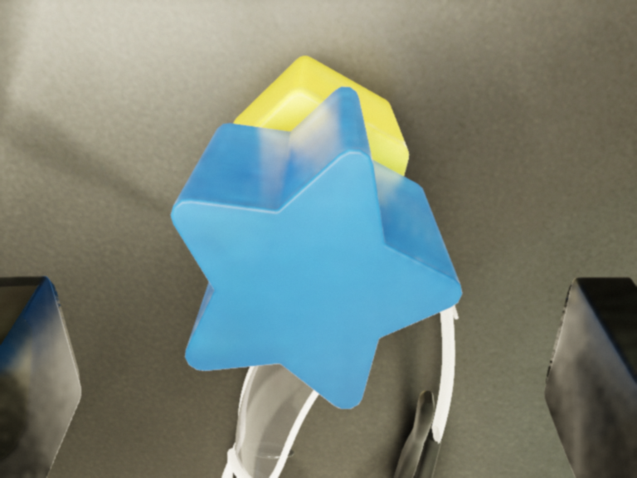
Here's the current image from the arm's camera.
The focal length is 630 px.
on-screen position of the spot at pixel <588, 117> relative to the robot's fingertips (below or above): above
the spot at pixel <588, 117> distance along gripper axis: 3 inches
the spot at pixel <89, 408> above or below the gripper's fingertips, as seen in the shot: below
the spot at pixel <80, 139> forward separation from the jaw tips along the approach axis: 3 inches
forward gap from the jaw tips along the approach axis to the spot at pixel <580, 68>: 3 inches
